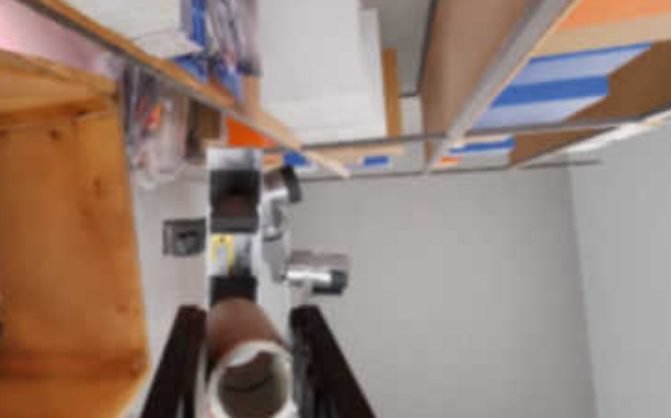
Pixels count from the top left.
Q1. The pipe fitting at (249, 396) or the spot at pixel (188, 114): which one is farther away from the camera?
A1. The spot at pixel (188, 114).

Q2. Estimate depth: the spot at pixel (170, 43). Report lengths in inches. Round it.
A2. 19 in.

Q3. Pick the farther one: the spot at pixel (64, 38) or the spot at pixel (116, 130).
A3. The spot at pixel (64, 38).

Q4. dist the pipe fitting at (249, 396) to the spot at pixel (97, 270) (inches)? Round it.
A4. 19 in.

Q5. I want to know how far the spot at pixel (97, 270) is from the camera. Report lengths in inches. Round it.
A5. 21 in.

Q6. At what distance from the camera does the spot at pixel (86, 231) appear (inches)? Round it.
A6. 21 in.

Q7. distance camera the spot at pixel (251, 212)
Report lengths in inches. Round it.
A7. 10 in.

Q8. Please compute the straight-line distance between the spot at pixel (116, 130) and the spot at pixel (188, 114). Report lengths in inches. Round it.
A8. 43 in.

